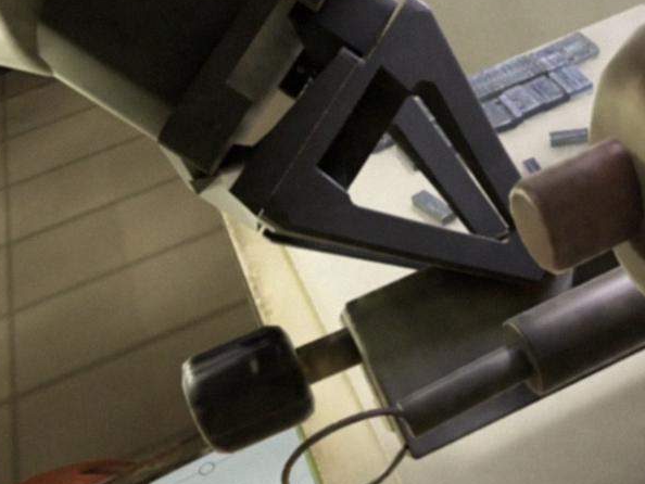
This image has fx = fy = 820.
The surface at (607, 58) from the metal type block at (522, 100), distance?
Roughly 6.3cm.
Can you tell how far the metal type block at (522, 100) is from the camera?
Roughly 42.9cm.
Where along the depth axis is the surface at (485, 409), counting from the camera?
Roughly 21.8cm.
Range to the surface at (357, 315)?
Roughly 22.4cm.
Say whether the surface at (607, 58) is located less than 100cm from the camera that shot this.
Yes.
Depth order question: does the surface at (563, 131) come after the surface at (483, 411) going away from the camera?
Yes.
Between the surface at (462, 447) and the surface at (485, 409), what's the distance?
Roughly 7.7cm.
Of the surface at (462, 447) and the surface at (339, 200), which one is farther from the camera?
The surface at (462, 447).
